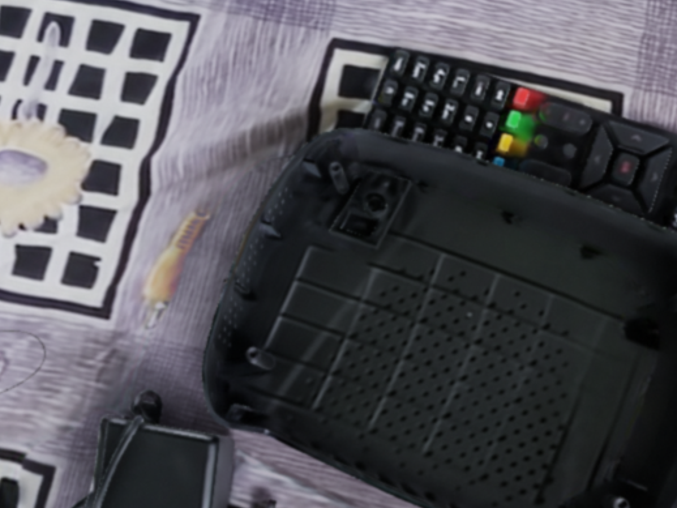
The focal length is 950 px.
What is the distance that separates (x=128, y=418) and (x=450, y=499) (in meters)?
0.130

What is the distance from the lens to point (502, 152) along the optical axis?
1.262 feet

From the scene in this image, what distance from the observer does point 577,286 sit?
1.217ft

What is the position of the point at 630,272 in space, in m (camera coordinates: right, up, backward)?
(0.114, -0.007, -0.370)

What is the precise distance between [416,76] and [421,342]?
0.110 m

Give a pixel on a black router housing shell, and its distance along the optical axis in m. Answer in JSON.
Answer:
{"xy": [408, 365], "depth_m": 0.371}

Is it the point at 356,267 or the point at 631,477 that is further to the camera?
the point at 356,267

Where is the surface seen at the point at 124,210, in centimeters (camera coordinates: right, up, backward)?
(-9.0, 1.8, -39.8)

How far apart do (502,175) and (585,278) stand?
0.172ft

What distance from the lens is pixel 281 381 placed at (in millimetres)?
374

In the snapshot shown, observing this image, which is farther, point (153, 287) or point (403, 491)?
point (153, 287)

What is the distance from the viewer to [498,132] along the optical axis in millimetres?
388

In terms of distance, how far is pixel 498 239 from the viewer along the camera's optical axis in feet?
1.240

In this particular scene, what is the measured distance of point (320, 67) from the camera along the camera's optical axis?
1.319 ft

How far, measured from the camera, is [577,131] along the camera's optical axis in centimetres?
38.2

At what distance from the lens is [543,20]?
0.400 metres

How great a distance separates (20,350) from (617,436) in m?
0.241

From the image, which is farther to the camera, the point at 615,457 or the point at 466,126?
the point at 466,126
